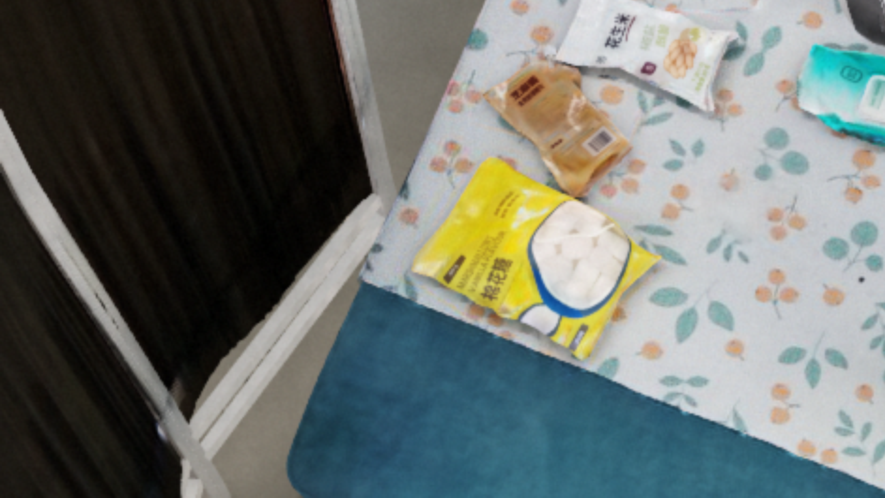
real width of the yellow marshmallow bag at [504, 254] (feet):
0.5
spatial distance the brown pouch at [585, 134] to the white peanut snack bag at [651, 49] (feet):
0.4
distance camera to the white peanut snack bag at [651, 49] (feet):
14.4
